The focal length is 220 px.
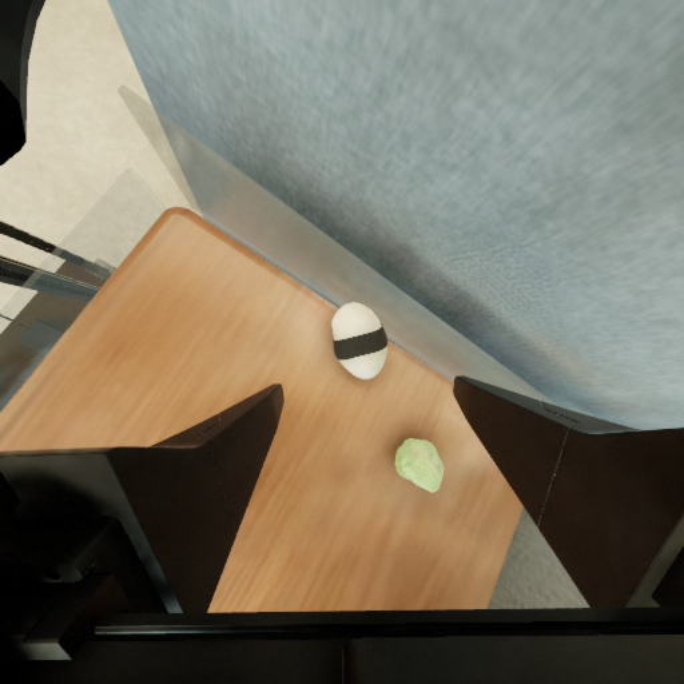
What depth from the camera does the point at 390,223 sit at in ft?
0.517

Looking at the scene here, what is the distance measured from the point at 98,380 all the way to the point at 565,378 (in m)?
0.397

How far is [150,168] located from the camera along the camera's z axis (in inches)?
27.59

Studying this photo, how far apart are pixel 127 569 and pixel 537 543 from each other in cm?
31.5

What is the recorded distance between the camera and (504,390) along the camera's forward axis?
3.32 inches

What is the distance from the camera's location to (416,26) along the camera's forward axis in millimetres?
81

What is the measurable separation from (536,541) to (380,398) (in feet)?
0.693

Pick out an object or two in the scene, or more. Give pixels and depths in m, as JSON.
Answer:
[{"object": "white toy sushi", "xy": [354, 337], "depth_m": 0.135}]

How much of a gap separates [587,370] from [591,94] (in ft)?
0.735

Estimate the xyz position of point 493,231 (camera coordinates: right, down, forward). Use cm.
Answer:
(9.4, -6.8, 13.3)

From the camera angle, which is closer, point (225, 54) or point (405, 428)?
point (225, 54)

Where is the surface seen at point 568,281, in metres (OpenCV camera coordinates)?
(0.148, -0.040, 0.142)

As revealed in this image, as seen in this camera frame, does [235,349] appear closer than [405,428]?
Yes

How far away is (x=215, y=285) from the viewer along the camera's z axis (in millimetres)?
148

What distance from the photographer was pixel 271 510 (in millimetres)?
154

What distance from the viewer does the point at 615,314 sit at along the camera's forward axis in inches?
5.86

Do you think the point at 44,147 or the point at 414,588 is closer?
the point at 414,588

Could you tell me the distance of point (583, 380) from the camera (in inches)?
8.66
